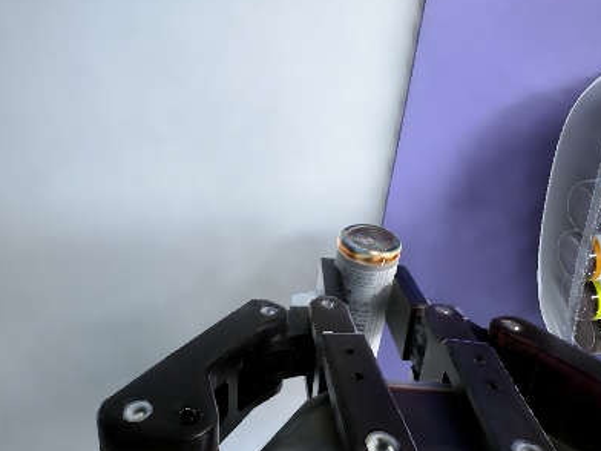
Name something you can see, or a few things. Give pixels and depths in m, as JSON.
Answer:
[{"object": "clear clamshell food box", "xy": [577, 212], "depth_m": 0.155}]

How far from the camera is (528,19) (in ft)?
0.514

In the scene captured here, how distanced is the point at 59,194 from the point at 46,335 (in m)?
0.099

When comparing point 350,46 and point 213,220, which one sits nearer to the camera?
point 350,46

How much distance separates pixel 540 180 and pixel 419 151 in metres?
0.058

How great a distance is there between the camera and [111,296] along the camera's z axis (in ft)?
0.740

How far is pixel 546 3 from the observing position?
0.506ft

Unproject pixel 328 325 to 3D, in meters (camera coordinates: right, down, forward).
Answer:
(0.008, 0.028, 0.112)

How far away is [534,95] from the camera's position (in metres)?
0.170

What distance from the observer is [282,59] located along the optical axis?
0.544 ft

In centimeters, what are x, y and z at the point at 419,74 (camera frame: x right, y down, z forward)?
(4.7, -6.0, 16.6)

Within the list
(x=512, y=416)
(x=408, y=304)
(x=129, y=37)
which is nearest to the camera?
(x=512, y=416)

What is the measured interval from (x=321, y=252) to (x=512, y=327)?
0.345 feet

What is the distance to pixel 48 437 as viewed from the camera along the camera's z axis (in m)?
0.289

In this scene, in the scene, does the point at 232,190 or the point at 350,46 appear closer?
the point at 350,46

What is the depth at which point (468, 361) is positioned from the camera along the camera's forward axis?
9.5cm

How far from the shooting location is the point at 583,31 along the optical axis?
0.521 feet

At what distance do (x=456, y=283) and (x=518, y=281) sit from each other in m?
0.032
